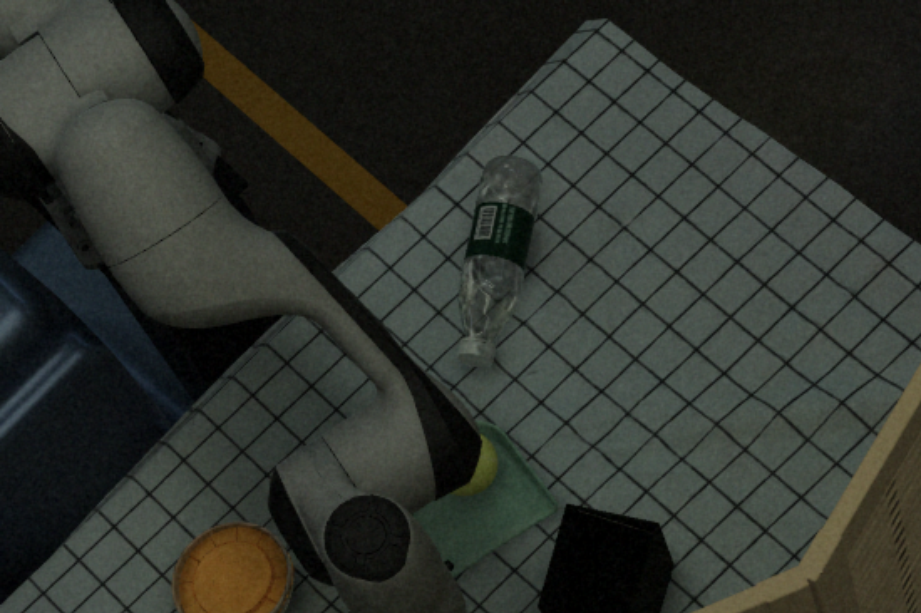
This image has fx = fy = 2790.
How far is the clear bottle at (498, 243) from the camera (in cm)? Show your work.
Real size ≈ 19.0 cm
Edge pixels: (479, 338), (517, 155)
Apparent size = √((517 − 479)² + (338 − 155)²) = 187 px
Depth = focal length × real size ÷ apparent size = 2790 × 19.0 ÷ 187 = 283.5 cm
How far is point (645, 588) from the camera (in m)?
2.522
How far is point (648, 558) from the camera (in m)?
2.511
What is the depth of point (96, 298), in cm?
338.7
